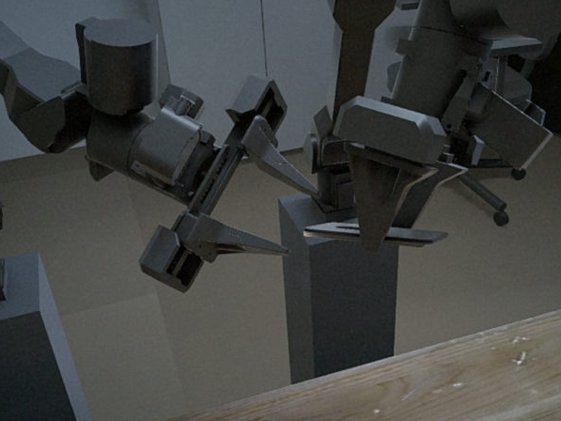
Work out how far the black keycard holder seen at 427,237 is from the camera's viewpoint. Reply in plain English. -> Looks like 18.1in.
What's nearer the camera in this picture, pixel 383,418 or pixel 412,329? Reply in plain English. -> Pretty sure it's pixel 383,418.
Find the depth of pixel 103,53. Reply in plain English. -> 19.8in or so.
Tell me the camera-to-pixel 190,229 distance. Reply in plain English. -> The depth is 20.4in.
